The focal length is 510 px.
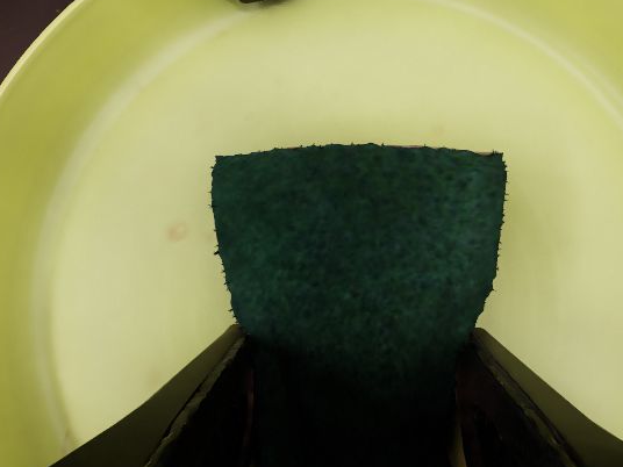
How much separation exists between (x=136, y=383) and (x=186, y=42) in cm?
8.6

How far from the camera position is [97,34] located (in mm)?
122

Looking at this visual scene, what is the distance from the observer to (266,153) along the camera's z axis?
0.303ft

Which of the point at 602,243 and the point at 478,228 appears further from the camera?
the point at 602,243

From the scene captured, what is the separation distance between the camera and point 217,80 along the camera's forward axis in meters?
0.132

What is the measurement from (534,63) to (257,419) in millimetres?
107

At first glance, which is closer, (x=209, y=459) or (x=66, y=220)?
(x=209, y=459)

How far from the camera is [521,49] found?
0.127 meters

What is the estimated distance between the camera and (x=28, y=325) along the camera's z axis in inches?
5.12

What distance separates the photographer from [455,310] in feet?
0.290

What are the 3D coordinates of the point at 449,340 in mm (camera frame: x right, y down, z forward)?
(25, 19, 91)

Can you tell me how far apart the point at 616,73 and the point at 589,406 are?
0.082 meters

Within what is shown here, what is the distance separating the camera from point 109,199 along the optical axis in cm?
13.2

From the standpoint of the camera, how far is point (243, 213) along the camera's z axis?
92 millimetres

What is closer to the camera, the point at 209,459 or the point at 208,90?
the point at 209,459

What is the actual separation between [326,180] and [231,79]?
0.055m

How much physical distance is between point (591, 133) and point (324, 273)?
8.4 cm

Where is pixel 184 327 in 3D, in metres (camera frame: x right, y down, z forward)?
(-0.031, 0.023, 0.129)

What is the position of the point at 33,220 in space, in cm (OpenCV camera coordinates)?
(-6.8, -0.3, 13.0)

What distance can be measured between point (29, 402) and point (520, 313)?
120 mm

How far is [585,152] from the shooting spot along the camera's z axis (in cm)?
12.5
